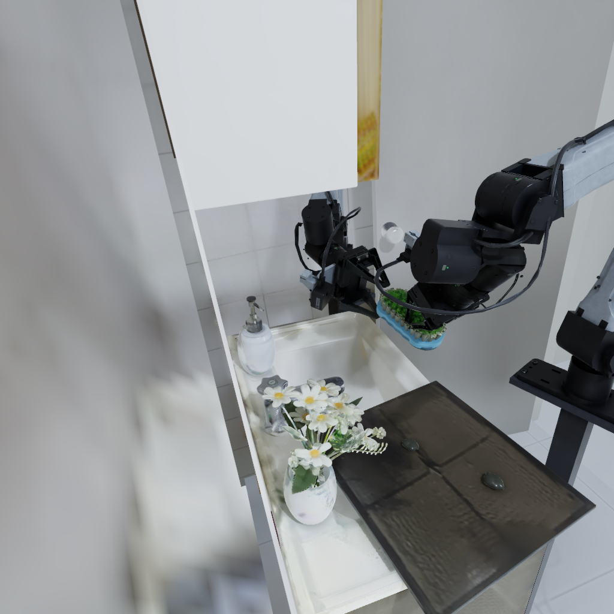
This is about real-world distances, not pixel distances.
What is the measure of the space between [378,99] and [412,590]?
485 millimetres

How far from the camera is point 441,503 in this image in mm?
526

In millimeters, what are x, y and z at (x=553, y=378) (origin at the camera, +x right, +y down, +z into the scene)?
(429, 125, 697)

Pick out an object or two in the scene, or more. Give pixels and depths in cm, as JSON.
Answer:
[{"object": "white soap dispenser", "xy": [255, 343], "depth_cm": 75.0}, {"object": "daisy bouquet", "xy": [326, 418], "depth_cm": 48.4}]

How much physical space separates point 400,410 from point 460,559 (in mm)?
243

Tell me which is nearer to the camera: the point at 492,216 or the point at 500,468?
the point at 492,216

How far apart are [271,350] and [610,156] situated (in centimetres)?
57.8

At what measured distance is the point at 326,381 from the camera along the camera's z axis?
0.684 metres

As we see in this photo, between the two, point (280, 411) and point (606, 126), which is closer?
point (606, 126)

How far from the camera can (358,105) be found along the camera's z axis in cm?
24.6

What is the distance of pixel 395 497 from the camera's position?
536 millimetres

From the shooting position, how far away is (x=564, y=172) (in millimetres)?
429

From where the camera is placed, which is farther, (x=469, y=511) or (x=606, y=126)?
(x=469, y=511)

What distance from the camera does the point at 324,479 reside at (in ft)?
1.494

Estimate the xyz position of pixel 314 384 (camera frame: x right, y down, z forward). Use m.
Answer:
(0.010, 0.100, 0.516)

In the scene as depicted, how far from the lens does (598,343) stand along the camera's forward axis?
56.9 centimetres

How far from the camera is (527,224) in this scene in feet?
1.394

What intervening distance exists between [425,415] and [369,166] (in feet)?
1.666
